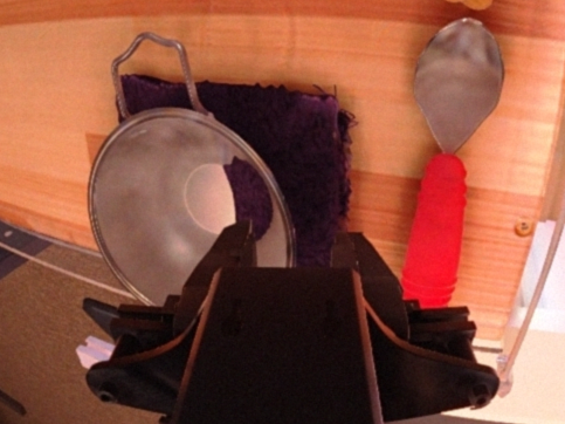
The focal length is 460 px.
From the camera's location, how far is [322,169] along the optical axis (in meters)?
0.172

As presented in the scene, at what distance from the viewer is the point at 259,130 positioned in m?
0.177

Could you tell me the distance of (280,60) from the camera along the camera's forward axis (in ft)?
0.557

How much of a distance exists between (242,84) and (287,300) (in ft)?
0.396

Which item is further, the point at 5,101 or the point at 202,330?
the point at 5,101

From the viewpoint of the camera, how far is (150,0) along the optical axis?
177mm

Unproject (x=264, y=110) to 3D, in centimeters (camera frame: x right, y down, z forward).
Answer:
(-0.7, -3.9, 17.5)

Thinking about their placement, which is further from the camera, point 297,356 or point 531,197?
point 531,197

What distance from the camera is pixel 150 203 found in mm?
207

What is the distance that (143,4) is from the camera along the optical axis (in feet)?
0.586

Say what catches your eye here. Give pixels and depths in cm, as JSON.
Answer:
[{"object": "spoon", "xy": [457, 97], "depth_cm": 15.0}, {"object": "round silver container", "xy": [170, 209], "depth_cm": 21.0}]

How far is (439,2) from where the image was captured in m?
0.139

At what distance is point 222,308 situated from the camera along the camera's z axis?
0.249 feet

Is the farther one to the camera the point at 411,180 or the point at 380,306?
the point at 411,180

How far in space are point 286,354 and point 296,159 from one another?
11.6 cm

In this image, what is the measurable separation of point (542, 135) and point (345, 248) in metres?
0.085

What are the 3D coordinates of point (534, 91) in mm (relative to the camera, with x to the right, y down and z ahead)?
(89, -41, 140)

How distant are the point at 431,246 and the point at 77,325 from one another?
139.9cm
